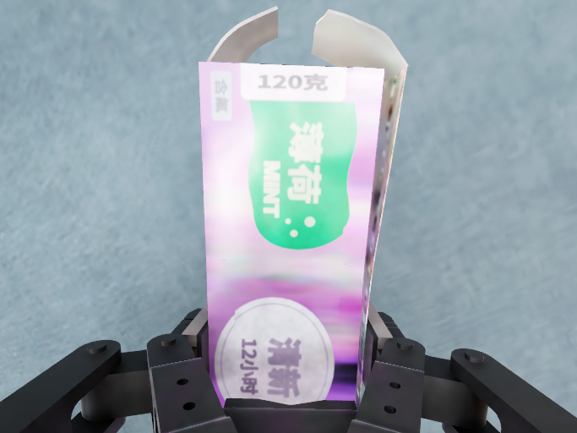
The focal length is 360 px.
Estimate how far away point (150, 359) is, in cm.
9.8
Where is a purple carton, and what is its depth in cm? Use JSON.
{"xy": [283, 283], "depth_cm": 12.0}
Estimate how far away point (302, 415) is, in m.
0.079
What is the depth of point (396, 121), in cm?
11.3
